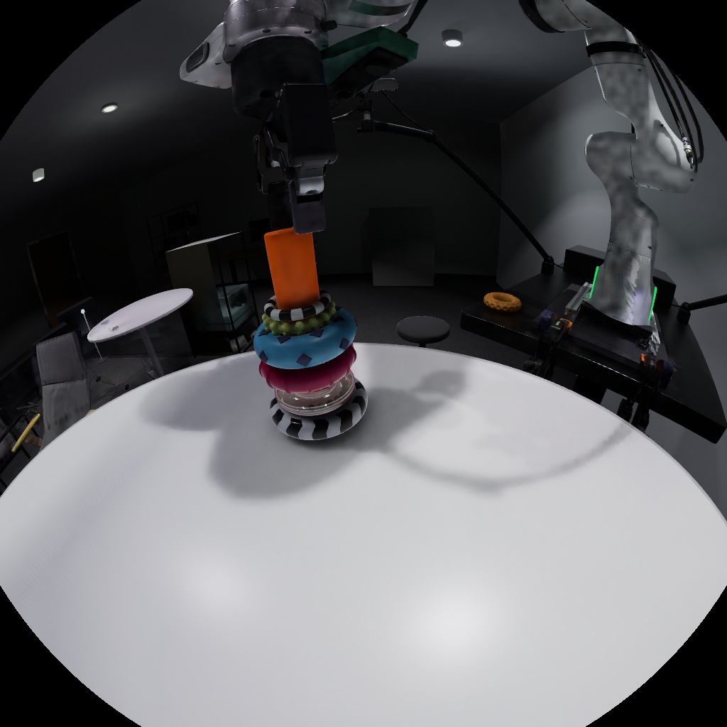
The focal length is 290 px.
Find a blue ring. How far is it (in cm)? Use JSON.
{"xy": [298, 347], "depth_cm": 22.5}
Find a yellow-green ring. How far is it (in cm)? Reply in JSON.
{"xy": [284, 329], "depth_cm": 23.1}
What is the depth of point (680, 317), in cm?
53.0
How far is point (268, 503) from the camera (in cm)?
22.0
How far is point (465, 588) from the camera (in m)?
0.148
